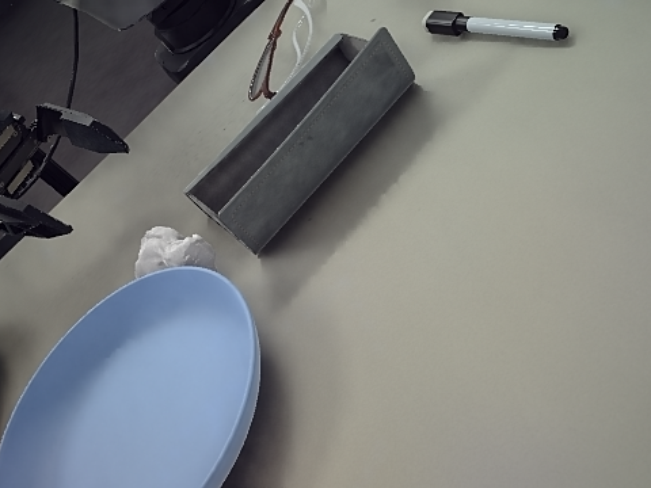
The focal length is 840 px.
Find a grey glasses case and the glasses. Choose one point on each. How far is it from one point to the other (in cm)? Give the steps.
Grey glasses case: at (311, 140), depth ≈ 50.5 cm
Glasses: at (263, 77), depth ≈ 61.3 cm
Offset in the image plane ≈ 6.9 cm
Depth offset = 61.3 - 50.5 = 10.8 cm
Total distance = sqrt(offset in the image plane^2 + depth offset^2) = sqrt(6.9^2 + 10.8^2) = 12.8 cm
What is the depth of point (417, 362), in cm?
41.2
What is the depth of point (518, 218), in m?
0.43
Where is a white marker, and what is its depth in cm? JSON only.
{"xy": [444, 22], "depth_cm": 54.6}
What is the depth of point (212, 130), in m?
0.66
